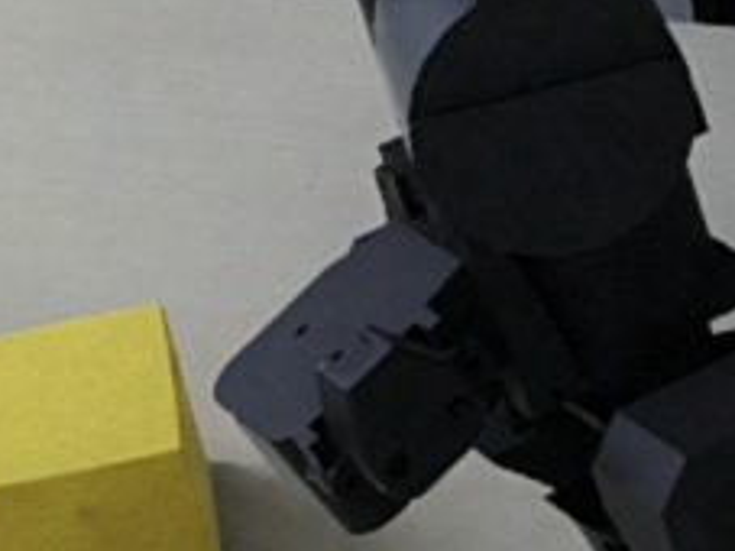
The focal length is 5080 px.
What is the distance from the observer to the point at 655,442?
105.5 centimetres

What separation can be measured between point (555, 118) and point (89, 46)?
0.562 meters

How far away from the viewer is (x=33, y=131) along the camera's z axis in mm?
1520

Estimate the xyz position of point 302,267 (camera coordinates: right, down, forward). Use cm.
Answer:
(-1.8, -0.2, 145.1)

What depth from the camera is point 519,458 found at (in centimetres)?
114.6

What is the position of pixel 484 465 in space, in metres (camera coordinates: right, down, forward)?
(0.031, 0.051, 1.376)

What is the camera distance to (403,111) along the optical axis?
1.005 meters

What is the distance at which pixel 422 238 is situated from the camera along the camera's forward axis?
1.107 meters

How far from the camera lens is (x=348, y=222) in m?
1.463

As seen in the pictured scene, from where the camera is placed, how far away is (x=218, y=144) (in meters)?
1.500

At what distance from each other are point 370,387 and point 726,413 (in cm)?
7.4

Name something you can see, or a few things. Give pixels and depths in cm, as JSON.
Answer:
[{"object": "yellow cube", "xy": [69, 491], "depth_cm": 131.7}]

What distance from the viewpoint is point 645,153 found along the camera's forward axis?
1.004 m
